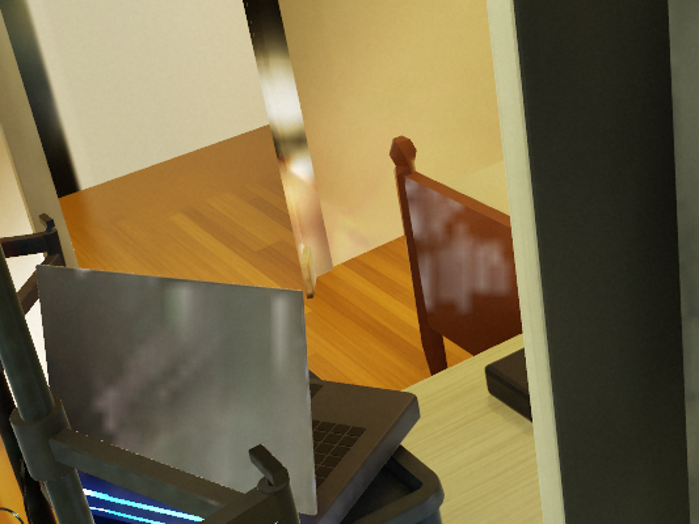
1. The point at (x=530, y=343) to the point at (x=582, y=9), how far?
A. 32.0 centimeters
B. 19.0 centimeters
B
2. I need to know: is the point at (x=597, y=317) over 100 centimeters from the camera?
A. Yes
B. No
B
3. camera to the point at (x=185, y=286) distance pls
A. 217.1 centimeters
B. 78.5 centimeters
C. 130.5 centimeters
C
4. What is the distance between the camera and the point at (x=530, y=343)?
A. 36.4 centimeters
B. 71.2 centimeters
B
